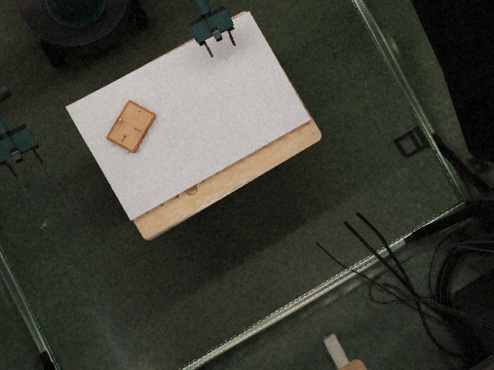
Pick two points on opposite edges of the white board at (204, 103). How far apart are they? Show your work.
Real size ≈ 79.7 cm
Edges: (98, 163), (278, 63)
Size in pixels = √((278 - 98)² + (163 - 63)²) = 206 px
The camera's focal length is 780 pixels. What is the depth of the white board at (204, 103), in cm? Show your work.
Depth = focal length × real size / size in pixels = 780 × 79.7 / 206 = 301.8 cm
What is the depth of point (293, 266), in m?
3.655
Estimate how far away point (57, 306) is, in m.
3.468
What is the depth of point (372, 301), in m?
3.703
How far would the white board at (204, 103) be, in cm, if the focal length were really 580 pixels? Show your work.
Depth = focal length × real size / size in pixels = 580 × 79.7 / 206 = 224.4 cm
